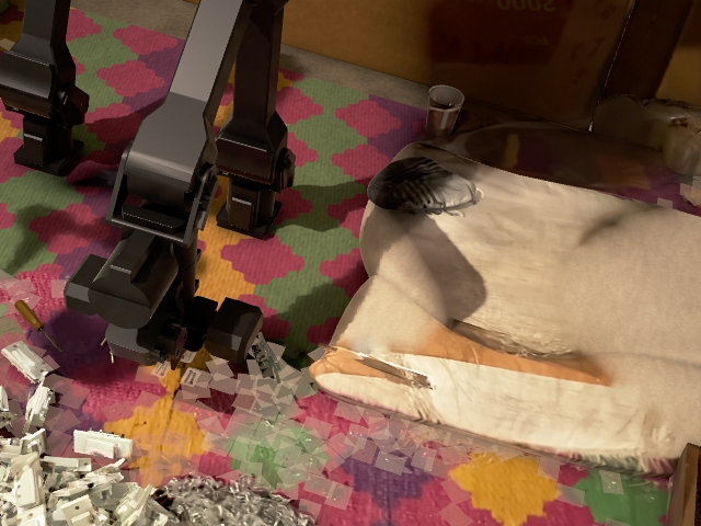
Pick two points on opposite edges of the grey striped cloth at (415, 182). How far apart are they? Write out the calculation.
Actual size ≈ 12.5 cm
Edges: (369, 185), (467, 180)
Apparent size = √((467 − 369)² + (185 − 180)²) = 98 px
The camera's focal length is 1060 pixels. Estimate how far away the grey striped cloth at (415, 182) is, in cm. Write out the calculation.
Depth = focal length × actual size / apparent size = 1060 × 12.5 / 98 = 135.2 cm
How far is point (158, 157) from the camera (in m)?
0.89
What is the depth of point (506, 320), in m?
1.15
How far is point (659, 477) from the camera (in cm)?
108.9
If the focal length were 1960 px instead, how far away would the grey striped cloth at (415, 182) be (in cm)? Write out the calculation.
Depth = focal length × actual size / apparent size = 1960 × 12.5 / 98 = 250.0 cm
